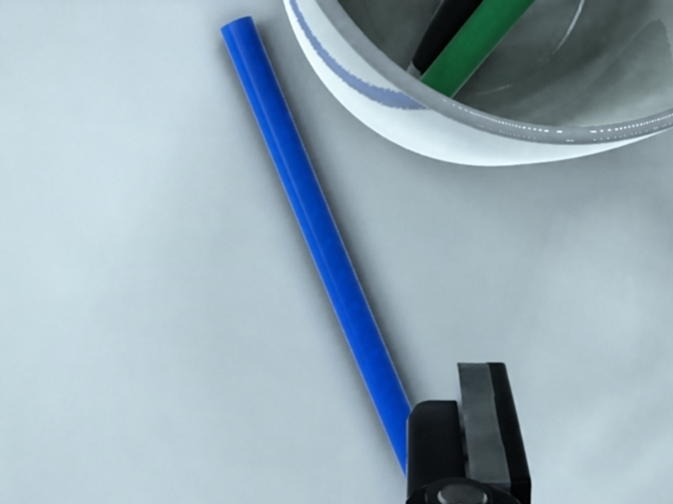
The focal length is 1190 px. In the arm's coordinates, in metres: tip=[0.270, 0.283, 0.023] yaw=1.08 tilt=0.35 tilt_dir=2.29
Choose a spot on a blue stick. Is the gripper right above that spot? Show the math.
Blue stick: pixel (334, 280)
Going straight down, the gripper lands at: (480, 367)
Offset right in the image ~ -0.035 m
Offset up in the image ~ 0.020 m
Image right, in the arm's axes = (cos(yaw), sin(yaw)) = (cos(1.08), sin(1.08)) = (0.471, 0.882)
Image up, in the arm's axes = (-sin(yaw), cos(yaw)) = (-0.882, 0.471)
Move = offset right * image right + offset up * image up = -0.035 * (0.471, 0.882) + 0.020 * (-0.882, 0.471) = (-0.034, -0.021) m
Target = tip + move = (0.270, 0.283) + (-0.034, -0.021) = (0.236, 0.262) m
Length of the move = sqrt((-0.034)**2 + (-0.021)**2) = 0.040 m
Lined up (within 0.02 m)? 0.040 >= 0.02, so no
